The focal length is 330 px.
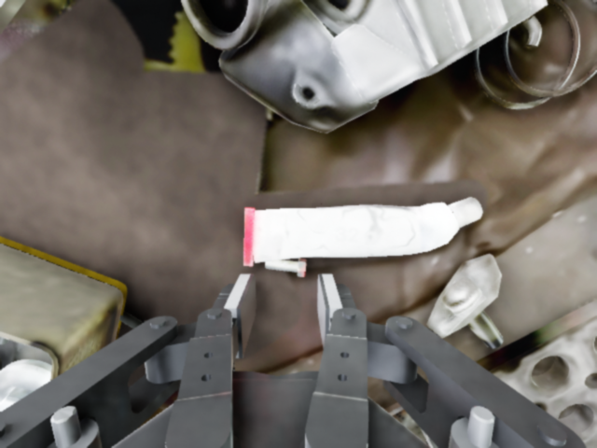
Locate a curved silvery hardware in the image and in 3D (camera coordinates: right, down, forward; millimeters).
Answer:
(533, 26), at (97, -82, 137)

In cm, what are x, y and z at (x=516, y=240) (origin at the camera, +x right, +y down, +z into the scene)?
(10.9, 0.8, 16.5)

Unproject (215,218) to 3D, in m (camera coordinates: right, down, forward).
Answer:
(-0.040, -0.003, 0.161)

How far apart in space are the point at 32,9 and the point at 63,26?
1.4 cm

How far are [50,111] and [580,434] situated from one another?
1.044 ft

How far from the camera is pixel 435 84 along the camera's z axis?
146 millimetres

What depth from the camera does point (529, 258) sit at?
0.17m

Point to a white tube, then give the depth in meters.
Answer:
[404,234], 0.146 meters

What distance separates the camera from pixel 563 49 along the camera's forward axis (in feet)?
0.47

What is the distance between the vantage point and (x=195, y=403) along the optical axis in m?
0.07

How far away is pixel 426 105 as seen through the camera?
0.487 feet

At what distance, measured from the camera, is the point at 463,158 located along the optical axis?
0.15 metres

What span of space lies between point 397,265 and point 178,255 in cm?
11.1

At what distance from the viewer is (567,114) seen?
15.0 cm

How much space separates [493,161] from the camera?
0.15 metres

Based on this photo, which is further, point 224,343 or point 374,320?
point 374,320

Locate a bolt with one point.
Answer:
(284, 266)

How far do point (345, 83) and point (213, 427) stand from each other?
109 millimetres

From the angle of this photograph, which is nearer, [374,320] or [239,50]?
[239,50]

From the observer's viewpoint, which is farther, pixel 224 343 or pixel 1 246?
pixel 1 246
